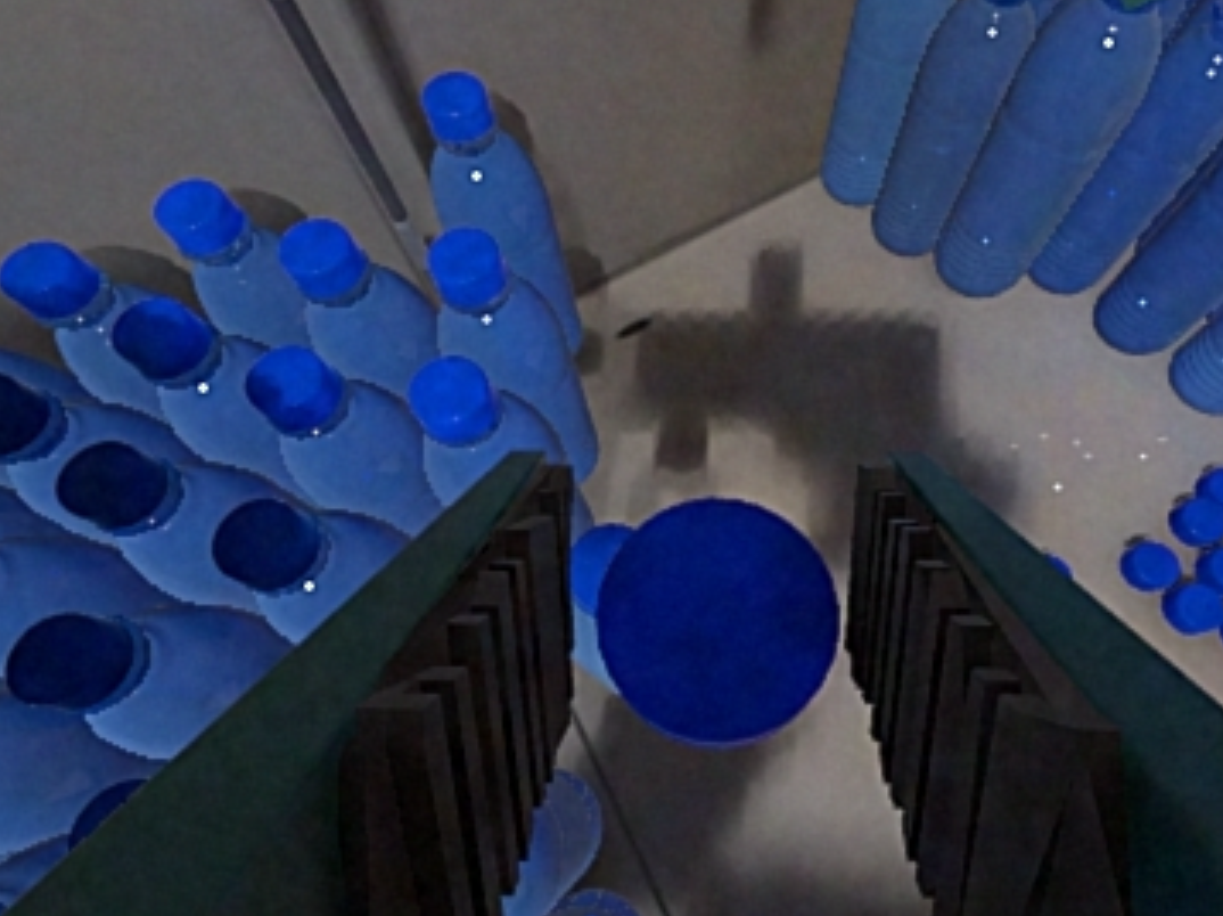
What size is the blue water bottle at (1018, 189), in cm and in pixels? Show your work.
True size ~ 16.5 cm
Opposite edges: (959, 293), (1123, 6)
Apparent size = sqrt((1123 - 959)**2 + (293 - 6)**2) = 331 px
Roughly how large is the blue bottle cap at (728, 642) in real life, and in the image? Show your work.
True size ~ 2.8 cm
Opposite edges: (662, 509), (774, 734)
Apparent size = sqrt((774 - 662)**2 + (734 - 509)**2) = 251 px
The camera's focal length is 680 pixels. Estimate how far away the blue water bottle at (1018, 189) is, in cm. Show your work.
Distance = focal length * true size / apparent size = 680 * 16.5 / 331 = 33.9 cm
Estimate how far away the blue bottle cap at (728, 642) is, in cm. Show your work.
Distance = focal length * true size / apparent size = 680 * 2.8 / 251 = 7.6 cm
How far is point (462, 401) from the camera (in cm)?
23.8
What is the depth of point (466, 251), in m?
0.263
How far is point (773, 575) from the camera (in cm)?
7.8
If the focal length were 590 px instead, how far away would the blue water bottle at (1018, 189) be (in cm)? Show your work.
Distance = focal length * true size / apparent size = 590 * 16.5 / 331 = 29.4 cm
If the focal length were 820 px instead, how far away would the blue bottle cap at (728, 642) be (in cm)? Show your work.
Distance = focal length * true size / apparent size = 820 * 2.8 / 251 = 9.1 cm
